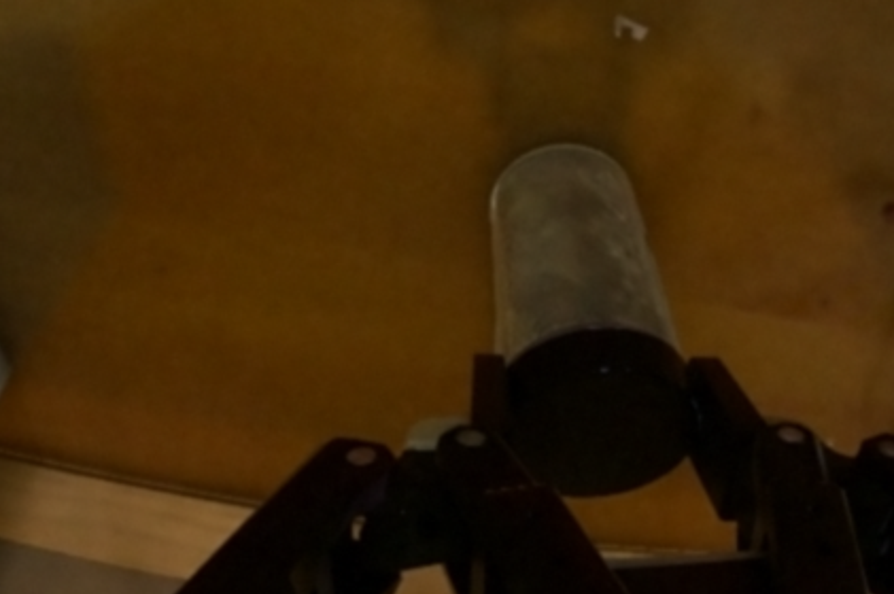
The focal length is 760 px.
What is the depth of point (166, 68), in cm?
19.4
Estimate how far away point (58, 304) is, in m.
0.250
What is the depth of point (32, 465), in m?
0.307
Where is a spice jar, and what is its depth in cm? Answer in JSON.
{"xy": [593, 253], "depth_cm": 17.3}
